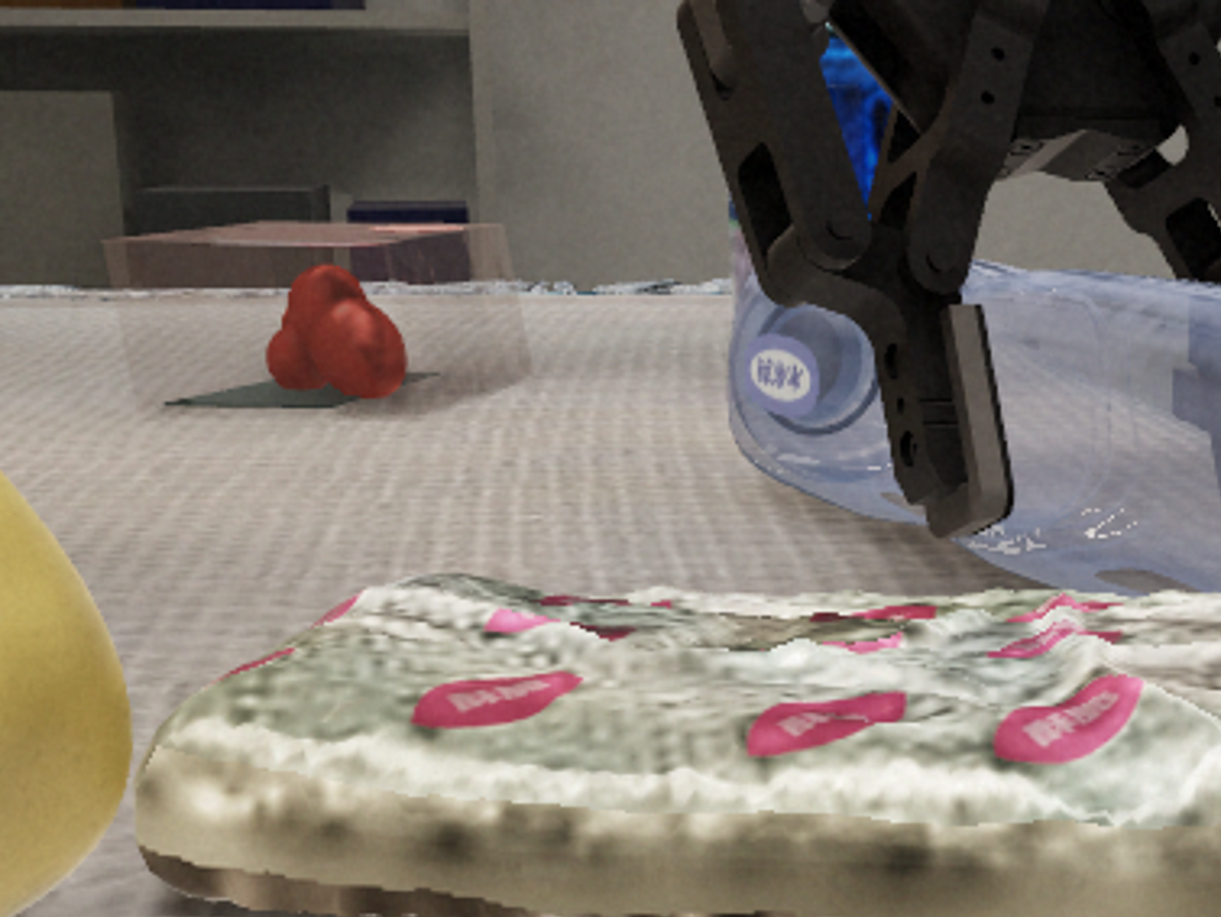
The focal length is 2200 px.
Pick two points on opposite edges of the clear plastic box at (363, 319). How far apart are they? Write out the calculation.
Real span ≈ 13.1 cm
Edges: (119, 319), (520, 319)
Span in the image = 520 - 119 = 401 px
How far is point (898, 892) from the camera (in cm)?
24.1
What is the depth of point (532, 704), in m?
0.258
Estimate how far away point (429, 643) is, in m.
0.272
